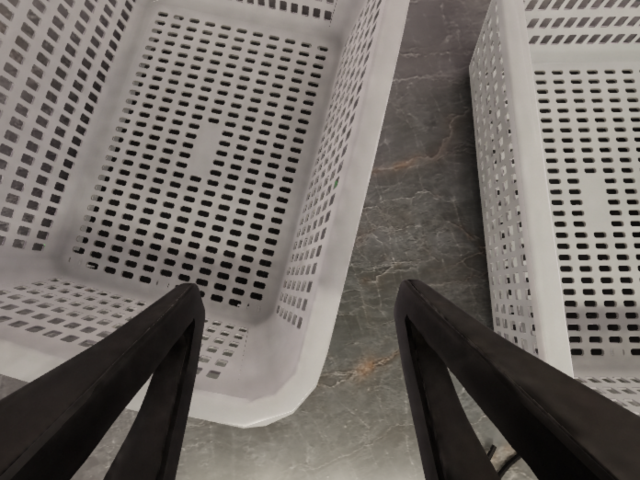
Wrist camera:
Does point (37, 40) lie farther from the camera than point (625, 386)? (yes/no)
no
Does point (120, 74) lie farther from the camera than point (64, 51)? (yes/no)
yes
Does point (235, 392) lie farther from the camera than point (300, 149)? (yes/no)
no
